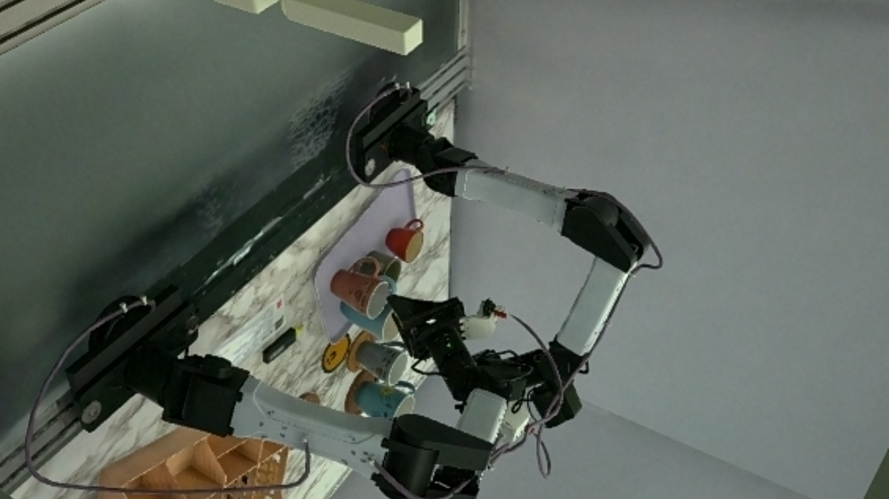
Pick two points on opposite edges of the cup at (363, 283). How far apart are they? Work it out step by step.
Physical span ≈ 8.9 cm
Opposite edges: (349, 305), (378, 262)
Span in the image = √((378 − 349)² + (305 − 262)²) = 52 px
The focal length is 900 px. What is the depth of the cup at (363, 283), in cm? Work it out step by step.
Depth = focal length × physical span ÷ span in the image = 900 × 8.9 ÷ 52 = 154.0 cm
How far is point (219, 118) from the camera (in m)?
1.190
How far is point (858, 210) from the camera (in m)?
1.515
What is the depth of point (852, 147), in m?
1.465
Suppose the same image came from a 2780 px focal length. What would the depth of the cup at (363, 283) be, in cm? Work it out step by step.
Depth = focal length × physical span ÷ span in the image = 2780 × 8.9 ÷ 52 = 475.8 cm
